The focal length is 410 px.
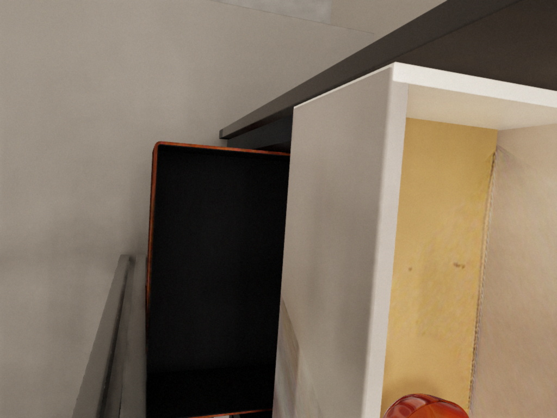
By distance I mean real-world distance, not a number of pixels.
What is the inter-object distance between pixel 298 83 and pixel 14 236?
1.724 ft

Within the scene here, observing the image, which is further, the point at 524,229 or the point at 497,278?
the point at 497,278

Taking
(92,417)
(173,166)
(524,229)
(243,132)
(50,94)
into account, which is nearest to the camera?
(92,417)

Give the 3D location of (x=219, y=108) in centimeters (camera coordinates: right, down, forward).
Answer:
(-10.1, -17.2, 70.2)

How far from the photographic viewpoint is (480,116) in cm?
29.4

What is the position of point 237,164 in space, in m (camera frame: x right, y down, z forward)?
(-0.054, -0.059, 0.544)

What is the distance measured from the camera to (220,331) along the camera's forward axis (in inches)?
21.86

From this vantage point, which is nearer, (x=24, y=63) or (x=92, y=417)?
(x=92, y=417)

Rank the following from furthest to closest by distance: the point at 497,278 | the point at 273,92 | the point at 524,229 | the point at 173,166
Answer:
1. the point at 273,92
2. the point at 173,166
3. the point at 497,278
4. the point at 524,229

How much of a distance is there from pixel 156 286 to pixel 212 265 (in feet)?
0.246

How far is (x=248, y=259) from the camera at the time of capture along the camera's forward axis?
0.559 metres

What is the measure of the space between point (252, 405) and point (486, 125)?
14.96 inches

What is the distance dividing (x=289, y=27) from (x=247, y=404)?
1.989ft

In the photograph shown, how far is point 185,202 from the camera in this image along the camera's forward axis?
1.730 ft

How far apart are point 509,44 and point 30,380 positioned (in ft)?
2.491

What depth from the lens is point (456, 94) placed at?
236 millimetres

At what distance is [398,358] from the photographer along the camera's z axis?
0.335 meters

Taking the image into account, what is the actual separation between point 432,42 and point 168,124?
559 mm

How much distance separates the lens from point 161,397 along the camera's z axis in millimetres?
476

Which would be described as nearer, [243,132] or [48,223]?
[243,132]

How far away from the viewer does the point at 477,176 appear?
34.4cm

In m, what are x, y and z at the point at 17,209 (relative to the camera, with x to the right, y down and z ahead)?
(-0.395, 0.001, 0.622)

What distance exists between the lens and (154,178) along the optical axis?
410 mm
